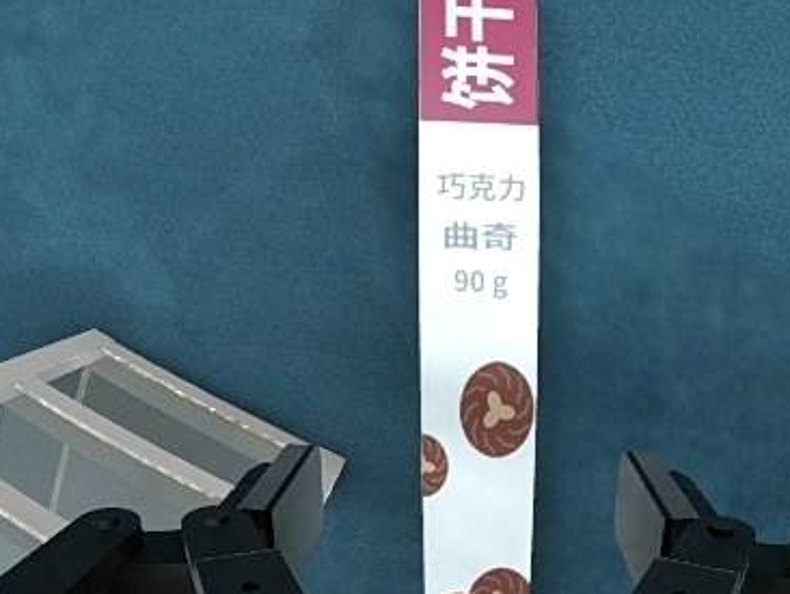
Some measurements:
Operator: How distant is pixel column 525, row 258 from the gripper fingertips?
Options: 6 cm | 10 cm | 18 cm | 3 cm
Robot: 10 cm
Operator: closer to the fingers: pixel column 482, row 204 or pixel column 439, row 27
Options: pixel column 439, row 27 | pixel column 482, row 204
Robot: pixel column 482, row 204
Operator: In this picture, how far from the camera is the long white box at column 465, row 124?
Options: 11 cm | 6 cm | 3 cm | 22 cm
Robot: 22 cm
